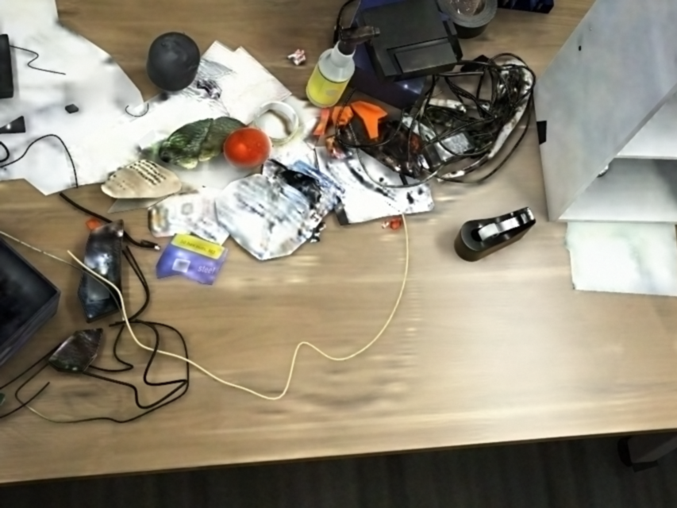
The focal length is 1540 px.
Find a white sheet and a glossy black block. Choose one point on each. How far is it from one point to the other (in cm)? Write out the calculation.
White sheet: pixel (251, 85), depth ≈ 294.0 cm
Glossy black block: pixel (99, 242), depth ≈ 271.5 cm
Difference across the image ≈ 39.0 cm
Depth difference = 294.0 - 271.5 = 22.5 cm
Distance = √(difference across the image² + depth difference²) = √(39.0² + 22.5²) = 45.0 cm
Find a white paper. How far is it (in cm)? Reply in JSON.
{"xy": [605, 250], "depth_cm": 301.5}
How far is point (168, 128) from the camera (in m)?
2.861
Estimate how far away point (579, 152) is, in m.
2.862
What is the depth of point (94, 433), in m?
2.623
